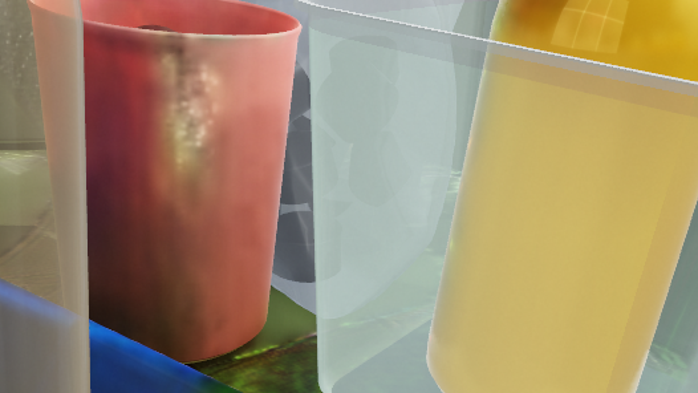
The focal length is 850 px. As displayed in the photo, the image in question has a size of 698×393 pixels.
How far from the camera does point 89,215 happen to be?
0.241 meters

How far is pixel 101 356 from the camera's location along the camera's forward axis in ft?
0.713

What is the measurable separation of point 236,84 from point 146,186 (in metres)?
0.038

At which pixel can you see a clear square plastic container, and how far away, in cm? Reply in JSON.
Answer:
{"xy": [461, 268], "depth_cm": 19.7}

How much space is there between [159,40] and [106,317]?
0.287ft

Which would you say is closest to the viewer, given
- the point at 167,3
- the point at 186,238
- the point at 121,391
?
the point at 121,391

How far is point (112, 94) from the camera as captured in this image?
224 mm

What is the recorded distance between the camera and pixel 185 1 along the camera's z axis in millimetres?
286

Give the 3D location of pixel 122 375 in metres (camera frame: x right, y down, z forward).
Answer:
(-0.057, 0.045, 0.213)

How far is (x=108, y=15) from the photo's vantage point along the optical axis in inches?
10.90

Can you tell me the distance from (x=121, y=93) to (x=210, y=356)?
88 millimetres

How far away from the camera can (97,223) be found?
241mm

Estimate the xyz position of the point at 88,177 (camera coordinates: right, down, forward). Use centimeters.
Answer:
(-7.3, -0.5, 23.6)

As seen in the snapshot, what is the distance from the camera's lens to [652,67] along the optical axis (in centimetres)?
19.4

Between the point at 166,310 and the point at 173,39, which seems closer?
the point at 173,39

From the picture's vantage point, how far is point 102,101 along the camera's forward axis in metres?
0.225

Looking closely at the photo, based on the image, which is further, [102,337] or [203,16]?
[203,16]

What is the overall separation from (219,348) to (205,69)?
0.295 feet
